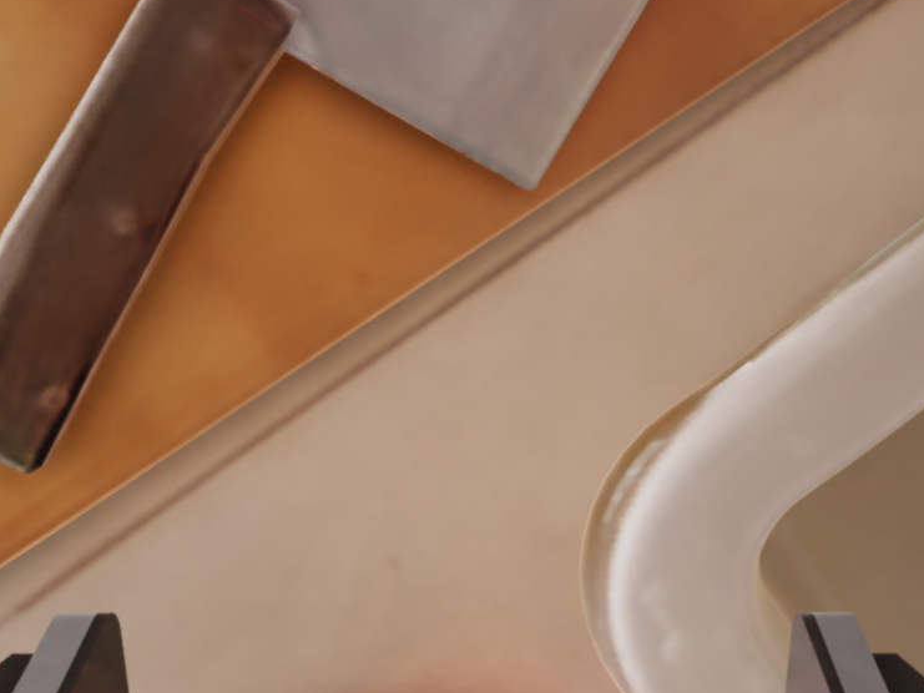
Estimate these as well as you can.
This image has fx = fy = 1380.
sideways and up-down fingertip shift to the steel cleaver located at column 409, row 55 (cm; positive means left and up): [1.6, 4.6]
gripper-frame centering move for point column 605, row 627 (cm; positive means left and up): [-3.3, -8.9]
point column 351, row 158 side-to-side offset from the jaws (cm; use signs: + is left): 3.2
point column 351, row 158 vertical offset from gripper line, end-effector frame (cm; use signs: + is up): 2.1
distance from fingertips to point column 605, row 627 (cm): 17.2
